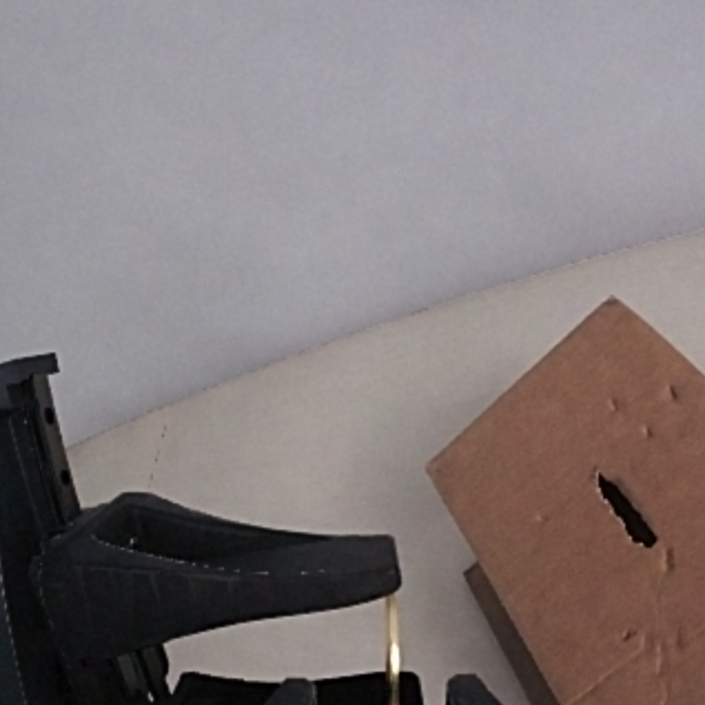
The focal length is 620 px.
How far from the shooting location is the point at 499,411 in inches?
11.86

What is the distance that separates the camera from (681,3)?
0.845ft

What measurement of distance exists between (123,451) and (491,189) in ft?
2.206

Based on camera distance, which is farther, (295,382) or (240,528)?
(295,382)

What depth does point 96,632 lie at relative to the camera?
0.109m

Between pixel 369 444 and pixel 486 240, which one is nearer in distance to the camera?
pixel 486 240

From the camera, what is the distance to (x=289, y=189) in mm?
442

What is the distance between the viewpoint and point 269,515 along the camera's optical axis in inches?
21.99

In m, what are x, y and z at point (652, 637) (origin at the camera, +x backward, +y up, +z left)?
(-0.197, -0.104, -0.114)

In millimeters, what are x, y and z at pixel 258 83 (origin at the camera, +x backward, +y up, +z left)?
(-362, 169, 59)

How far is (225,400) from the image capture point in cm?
71.5

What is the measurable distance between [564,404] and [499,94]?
18.9 centimetres

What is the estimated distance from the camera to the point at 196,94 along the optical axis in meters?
0.373

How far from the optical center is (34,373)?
13.0 cm

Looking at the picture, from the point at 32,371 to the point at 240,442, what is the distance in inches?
20.95

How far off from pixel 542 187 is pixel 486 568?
0.848 ft

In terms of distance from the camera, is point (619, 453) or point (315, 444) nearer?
point (619, 453)
